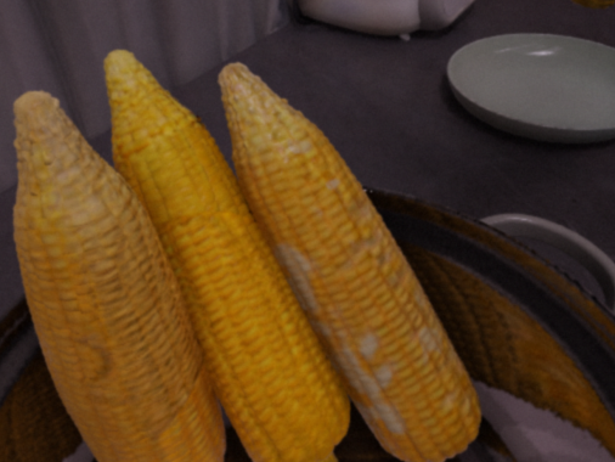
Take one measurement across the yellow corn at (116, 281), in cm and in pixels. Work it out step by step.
Real span ≈ 4.8 cm
Opposite edges: (29, 311), (170, 263)
Span in pixels = √((170 − 29)² + (311 − 263)²) = 149 px
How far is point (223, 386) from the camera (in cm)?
21.1
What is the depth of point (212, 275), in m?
0.202
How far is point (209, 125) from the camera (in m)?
0.562
